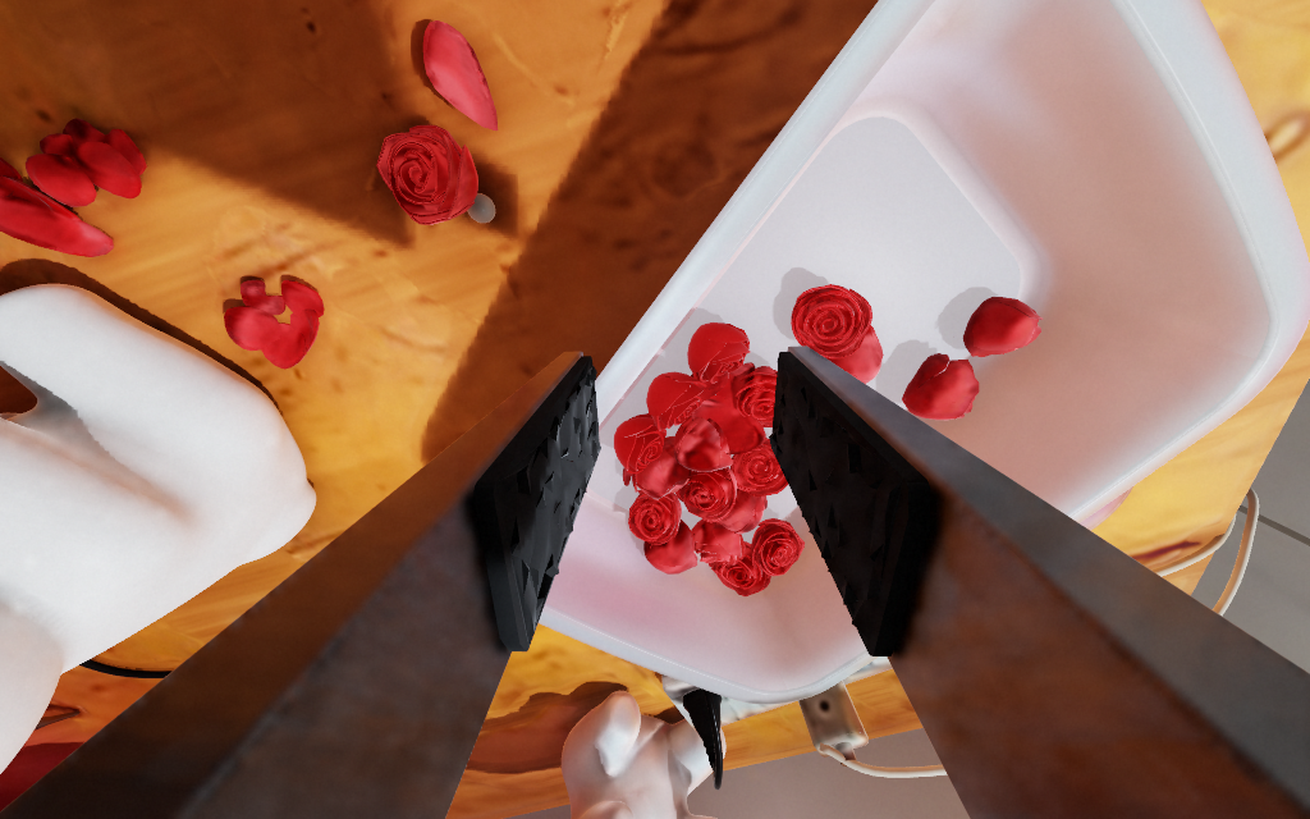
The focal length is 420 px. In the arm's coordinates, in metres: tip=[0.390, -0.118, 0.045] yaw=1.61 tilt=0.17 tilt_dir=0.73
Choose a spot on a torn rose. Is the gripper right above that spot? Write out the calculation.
Torn rose: at (63, 178)
Going straight down, the gripper lands at: (664, 332)
Error right in the image ≈ -0.204 m
Error up in the image ≈ 0.049 m
Image right, in the arm's axes = (cos(yaw), sin(yaw)) = (cos(1.61), sin(1.61)) = (-0.039, 0.999)
Image up, in the arm's axes = (-sin(yaw), cos(yaw)) = (-0.999, -0.039)
Move = error right × image right + error up × image up = -0.204 × (-0.039, 0.999) + 0.049 × (-0.999, -0.039) = (-0.041, -0.206) m
New position = tip + move = (0.390, -0.118) + (-0.041, -0.206) = (0.349, -0.324) m
Length of the move = √((-0.041)² + (-0.206)²) = 0.210 m
Lined up (within 0.02 m)? 0.210 ≥ 0.02, so no
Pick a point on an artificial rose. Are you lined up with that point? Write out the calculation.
Artificial rose: at (706, 355)
Going straight down, the gripper lands at: (664, 332)
Error right in the image ≈ 0.022 m
Error up in the image ≈ -0.026 m
Image right, in the arm's axes = (cos(yaw), sin(yaw)) = (cos(1.61), sin(1.61)) = (-0.039, 0.999)
Image up, in the arm's axes = (-sin(yaw), cos(yaw)) = (-0.999, -0.039)
Move = error right × image right + error up × image up = 0.022 × (-0.039, 0.999) + (-0.026) × (-0.999, -0.039) = (0.025, 0.023) m
New position = tip + move = (0.390, -0.118) + (0.025, 0.023) = (0.415, -0.095) m
Length of the move = √(0.025² + 0.023²) = 0.034 m
Lined up (within 0.02 m)? 0.034 ≥ 0.02, so no
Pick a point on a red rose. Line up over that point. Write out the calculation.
Red rose: at (650, 520)
Going straight down, the gripper lands at: (664, 332)
Error right in the image ≈ -0.006 m
Error up in the image ≈ -0.126 m
Image right, in the arm's axes = (cos(yaw), sin(yaw)) = (cos(1.61), sin(1.61)) = (-0.039, 0.999)
Image up, in the arm's axes = (-sin(yaw), cos(yaw)) = (-0.999, -0.039)
Move = error right × image right + error up × image up = -0.006 × (-0.039, 0.999) + (-0.126) × (-0.999, -0.039) = (0.126, -0.001) m
New position = tip + move = (0.390, -0.118) + (0.126, -0.001) = (0.516, -0.119) m
Length of the move = √(0.126² + (-0.001)²) = 0.126 m
Lined up before the move (within 0.02 m)? 0.126 ≥ 0.02, so no
